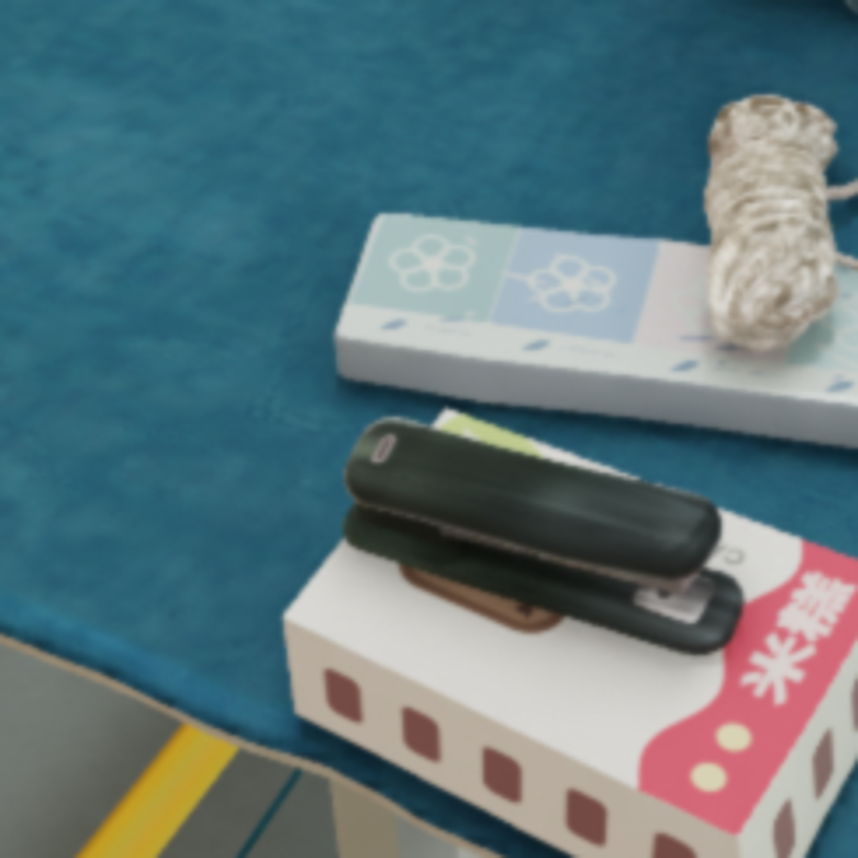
The distance between the lens and the black stapler is 0.666 m.
Based on the photo, the length of the black stapler is estimated at 0.130 m.
